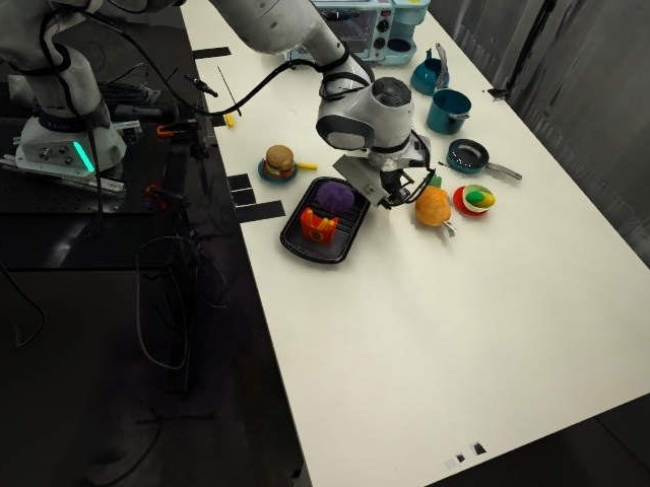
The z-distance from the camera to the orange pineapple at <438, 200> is 0.988 m.
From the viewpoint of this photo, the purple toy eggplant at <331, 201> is 0.999 m away.
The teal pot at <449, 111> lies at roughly 1.300 m from the camera.
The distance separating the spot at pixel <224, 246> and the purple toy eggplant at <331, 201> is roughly 1.015 m.
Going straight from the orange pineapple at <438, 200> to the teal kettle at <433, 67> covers 0.630 m.
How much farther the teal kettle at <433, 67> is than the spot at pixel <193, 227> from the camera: 0.357 m.
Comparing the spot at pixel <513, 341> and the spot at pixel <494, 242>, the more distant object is the spot at pixel <494, 242>.
